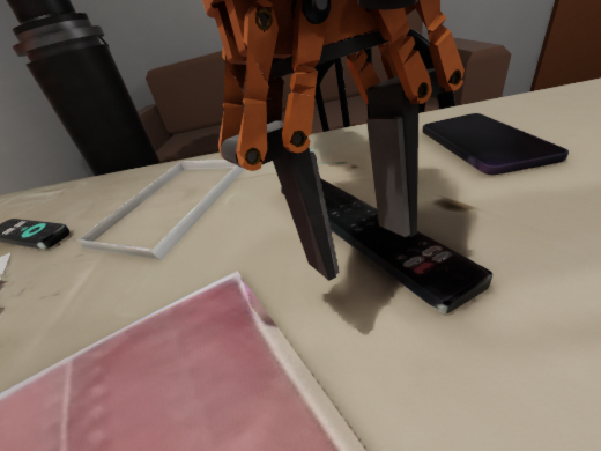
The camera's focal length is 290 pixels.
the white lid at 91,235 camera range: 34 centimeters
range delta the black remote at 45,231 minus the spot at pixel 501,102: -15 centimeters
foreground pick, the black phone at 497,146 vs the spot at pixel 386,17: the spot at pixel 386,17
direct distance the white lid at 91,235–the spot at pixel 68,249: 4 centimeters
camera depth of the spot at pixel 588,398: 16 centimeters
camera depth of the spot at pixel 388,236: 25 centimeters
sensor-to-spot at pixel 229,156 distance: 11 centimeters
